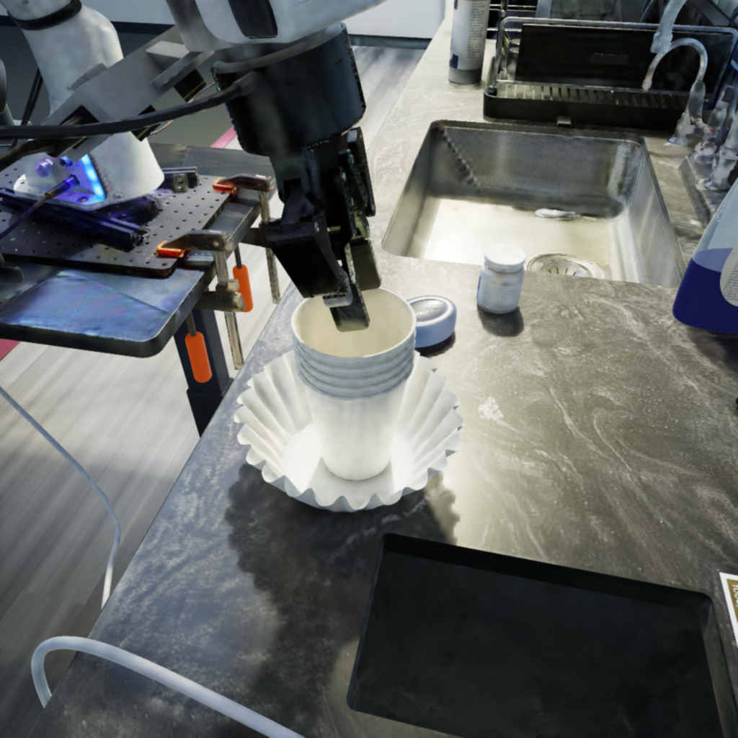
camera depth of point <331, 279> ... 33.3 cm
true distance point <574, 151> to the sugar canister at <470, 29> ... 36.0 cm
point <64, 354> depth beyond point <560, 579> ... 146.0 cm
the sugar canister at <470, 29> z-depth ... 124.0 cm
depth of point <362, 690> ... 88.6 cm
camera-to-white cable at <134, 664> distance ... 36.0 cm
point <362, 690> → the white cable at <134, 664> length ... 61.9 cm
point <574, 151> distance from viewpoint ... 113.5 cm
